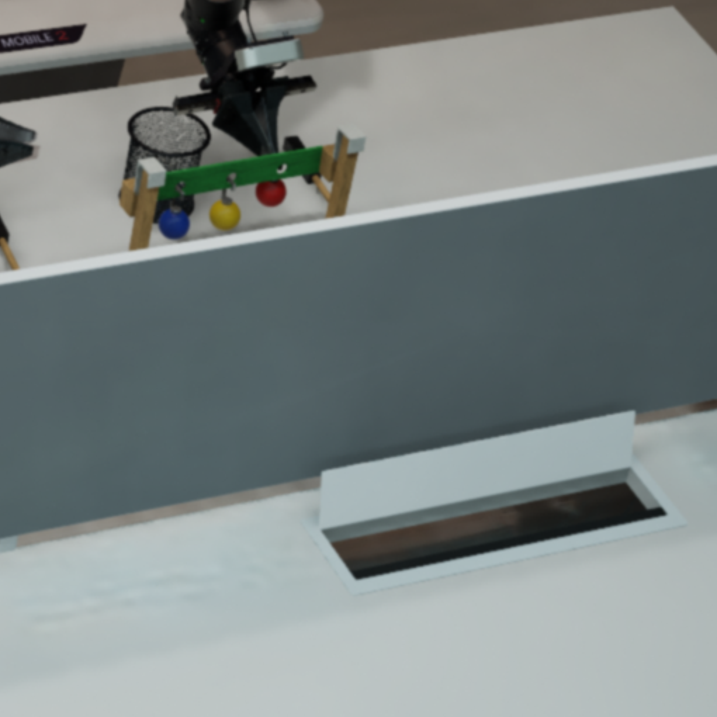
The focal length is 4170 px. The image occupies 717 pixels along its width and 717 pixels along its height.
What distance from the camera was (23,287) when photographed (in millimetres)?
3901

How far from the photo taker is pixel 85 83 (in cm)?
505.3

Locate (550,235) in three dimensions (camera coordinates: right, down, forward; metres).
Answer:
(0.193, -0.124, 4.199)

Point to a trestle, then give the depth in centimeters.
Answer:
(346,166), 446.2 centimeters

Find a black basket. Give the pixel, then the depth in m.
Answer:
(194, 152), 4.533 m

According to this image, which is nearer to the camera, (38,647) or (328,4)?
(38,647)

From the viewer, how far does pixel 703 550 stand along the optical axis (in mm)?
4308

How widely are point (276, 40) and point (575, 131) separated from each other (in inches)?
21.56

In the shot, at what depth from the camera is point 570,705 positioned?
13.399ft

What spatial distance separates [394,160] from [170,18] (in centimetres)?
34.5

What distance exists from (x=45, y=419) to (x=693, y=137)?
3.841 ft

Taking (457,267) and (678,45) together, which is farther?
(678,45)

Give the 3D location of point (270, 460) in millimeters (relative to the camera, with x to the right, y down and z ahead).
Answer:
(-89, 103, 4209)

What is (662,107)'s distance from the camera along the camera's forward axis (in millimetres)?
4946

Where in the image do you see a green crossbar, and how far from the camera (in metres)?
[263, 170], 4.463 metres

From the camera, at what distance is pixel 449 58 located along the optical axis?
16.234ft

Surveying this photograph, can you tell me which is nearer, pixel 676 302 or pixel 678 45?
pixel 676 302

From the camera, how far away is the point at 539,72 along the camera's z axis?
4.959 m

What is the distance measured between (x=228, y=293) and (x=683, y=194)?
1.701 ft

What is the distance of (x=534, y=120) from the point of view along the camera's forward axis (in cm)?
487.7
